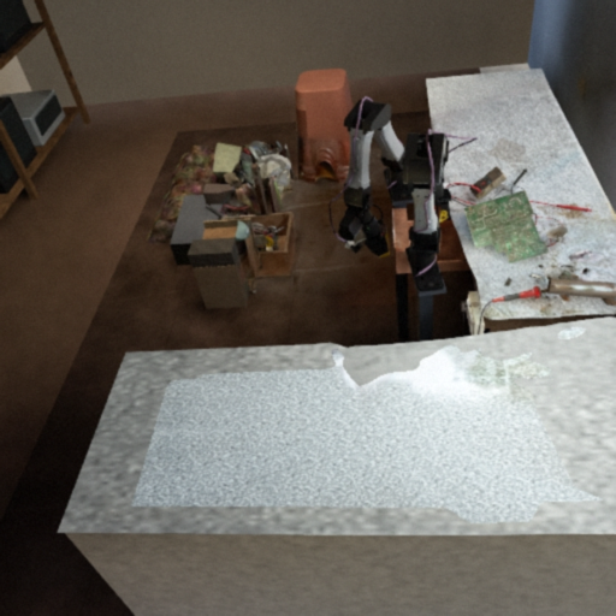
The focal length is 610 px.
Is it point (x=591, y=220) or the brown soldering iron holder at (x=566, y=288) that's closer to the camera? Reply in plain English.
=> From the camera's viewpoint, the closer of point (x=591, y=220) and the brown soldering iron holder at (x=566, y=288) is the brown soldering iron holder at (x=566, y=288).
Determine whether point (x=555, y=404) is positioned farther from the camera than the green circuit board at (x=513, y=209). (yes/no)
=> No.
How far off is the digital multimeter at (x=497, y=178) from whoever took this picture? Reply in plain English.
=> The digital multimeter at (x=497, y=178) sits 197 cm from the camera.
